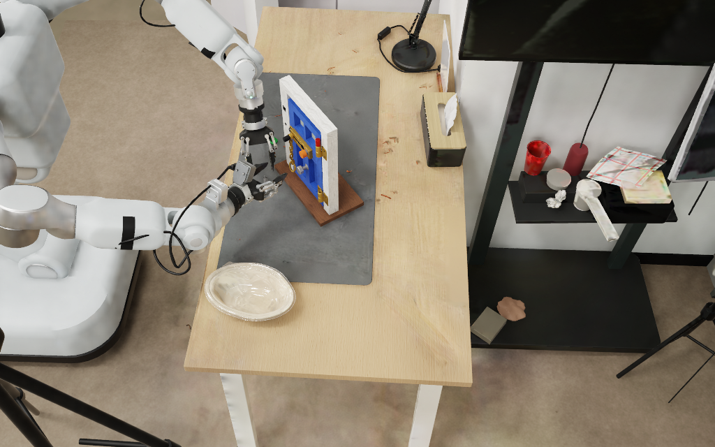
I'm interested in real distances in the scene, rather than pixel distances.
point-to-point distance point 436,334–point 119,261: 4.1 ft
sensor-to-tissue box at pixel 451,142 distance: 6.8 ft
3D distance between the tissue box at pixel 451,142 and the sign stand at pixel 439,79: 1.1 ft
